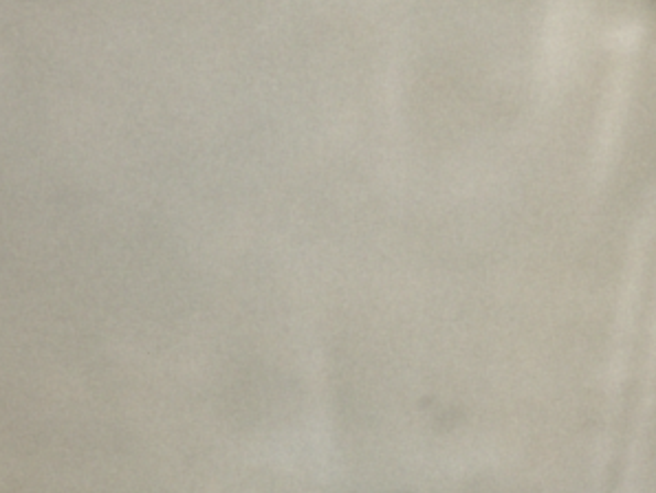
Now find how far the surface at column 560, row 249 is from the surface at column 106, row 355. 1.6 in
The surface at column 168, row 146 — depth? 1.6 in
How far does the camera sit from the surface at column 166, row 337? 2.0 in
